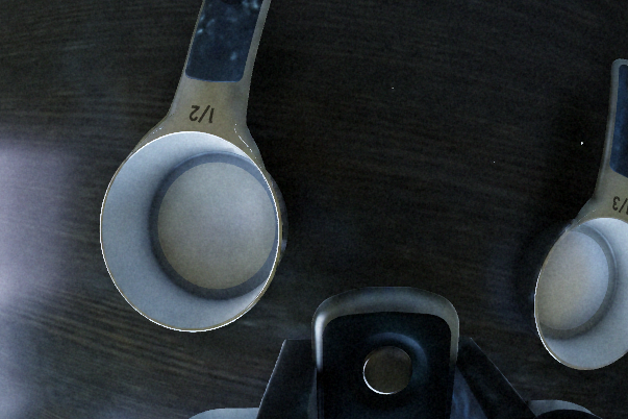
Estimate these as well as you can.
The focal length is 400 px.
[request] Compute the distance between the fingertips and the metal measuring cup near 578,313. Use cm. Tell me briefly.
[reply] About 13.3 cm from the metal measuring cup near 578,313.
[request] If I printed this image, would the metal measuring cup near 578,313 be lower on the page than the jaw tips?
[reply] No.
